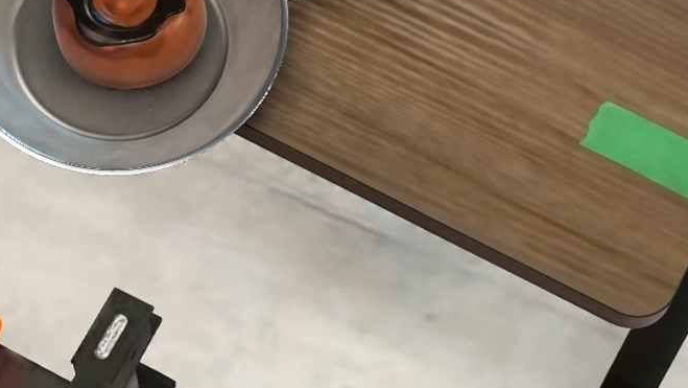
Along the camera's viewing axis, the brown toy doughnut near 120,20 is 2.7 feet out.
Relative to the camera, the surface at 439,364 sits at a depth of 5.1 feet.
Between the surface at 281,334 and the silver pan near 22,44, the one lying at greater depth is the surface at 281,334.
